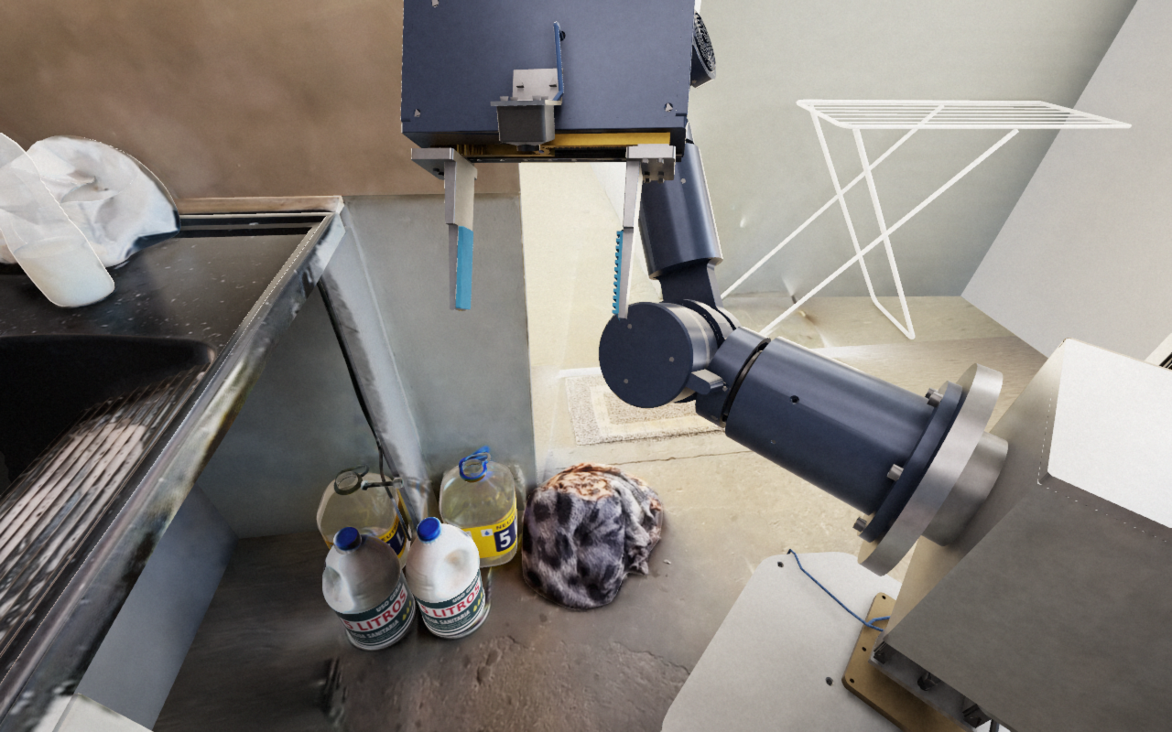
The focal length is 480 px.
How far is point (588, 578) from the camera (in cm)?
122.7
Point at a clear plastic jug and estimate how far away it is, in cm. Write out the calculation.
Position in the image: (486, 490)
Edges: (440, 513), (516, 507)
Apparent span = √((516 − 440)² + (513 − 507)²) = 76 px
True span ≈ 18.1 cm
Depth = focal length × true span / apparent span = 480 × 18.1 / 76 = 114.3 cm
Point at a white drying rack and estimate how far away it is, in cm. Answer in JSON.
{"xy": [915, 126], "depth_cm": 158.1}
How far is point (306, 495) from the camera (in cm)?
126.7
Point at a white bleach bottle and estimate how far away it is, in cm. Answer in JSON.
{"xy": [448, 581], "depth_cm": 102.2}
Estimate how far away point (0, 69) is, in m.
0.64
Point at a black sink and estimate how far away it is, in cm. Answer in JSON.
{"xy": [213, 289], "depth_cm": 62.2}
